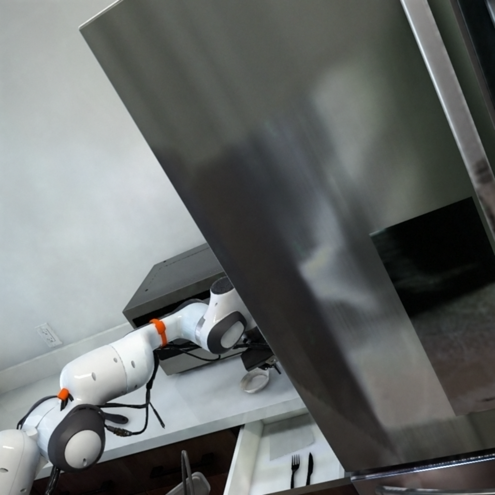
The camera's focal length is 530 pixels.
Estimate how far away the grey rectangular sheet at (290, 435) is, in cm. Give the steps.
Real size ≈ 12.9 cm
Endpoints: (269, 444), (310, 428)
Size in pixels = √((310 − 269)² + (444 − 428)²) = 44 px
Distance from the camera = focal length × real size / size in pixels = 530 × 12.9 / 44 = 155.4 cm
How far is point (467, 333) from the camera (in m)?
0.837
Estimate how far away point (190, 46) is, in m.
0.720
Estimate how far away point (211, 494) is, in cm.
163.4
